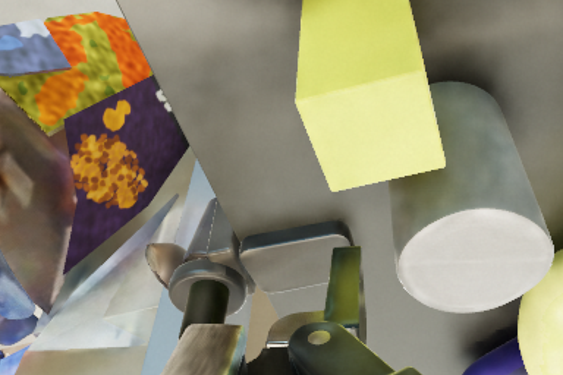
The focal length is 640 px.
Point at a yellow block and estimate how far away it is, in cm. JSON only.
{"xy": [368, 21], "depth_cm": 16.3}
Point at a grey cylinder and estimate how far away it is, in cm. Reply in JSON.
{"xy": [483, 229], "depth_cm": 17.0}
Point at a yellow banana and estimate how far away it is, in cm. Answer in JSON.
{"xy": [556, 368], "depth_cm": 25.5}
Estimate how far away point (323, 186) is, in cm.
24.2
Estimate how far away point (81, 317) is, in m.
0.817
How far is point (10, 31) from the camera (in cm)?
66.4
